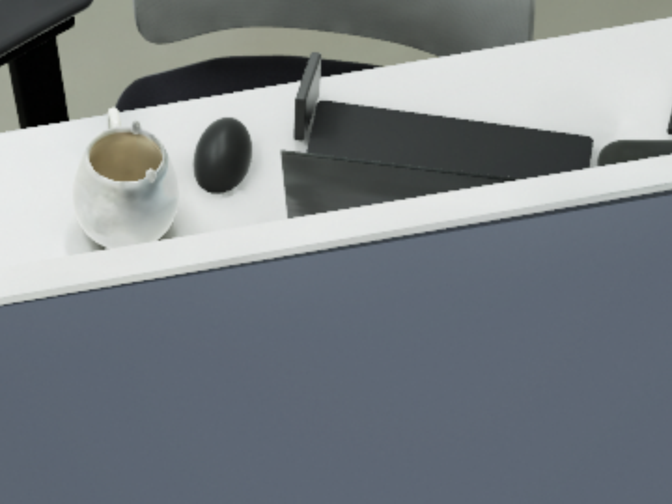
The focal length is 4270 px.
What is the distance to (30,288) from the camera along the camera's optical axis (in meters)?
3.679

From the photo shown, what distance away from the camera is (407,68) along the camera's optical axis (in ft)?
15.480

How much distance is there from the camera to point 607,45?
15.608 feet

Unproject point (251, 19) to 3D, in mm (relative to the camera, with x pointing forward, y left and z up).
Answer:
(5075, 101, 276)

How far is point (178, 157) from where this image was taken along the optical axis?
460.3cm

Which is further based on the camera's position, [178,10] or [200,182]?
[178,10]

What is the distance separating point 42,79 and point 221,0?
0.251 metres

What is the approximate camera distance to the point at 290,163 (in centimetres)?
433.4

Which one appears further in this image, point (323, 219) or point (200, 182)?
point (200, 182)

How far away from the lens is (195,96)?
5.023m

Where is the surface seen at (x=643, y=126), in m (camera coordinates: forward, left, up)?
(4.667, -0.336, 0.138)

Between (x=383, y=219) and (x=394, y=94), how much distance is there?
944 millimetres

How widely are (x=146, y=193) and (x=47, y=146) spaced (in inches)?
8.38

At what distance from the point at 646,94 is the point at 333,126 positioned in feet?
1.166

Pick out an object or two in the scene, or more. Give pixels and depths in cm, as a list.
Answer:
- dark grey box (308, 103): 461.1 cm
- cream-white vessel (140, 195): 443.3 cm
- computer mouse (230, 142): 456.5 cm

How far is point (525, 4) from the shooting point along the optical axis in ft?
16.076

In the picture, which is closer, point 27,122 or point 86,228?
point 86,228

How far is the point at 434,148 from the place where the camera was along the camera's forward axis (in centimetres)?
460.9
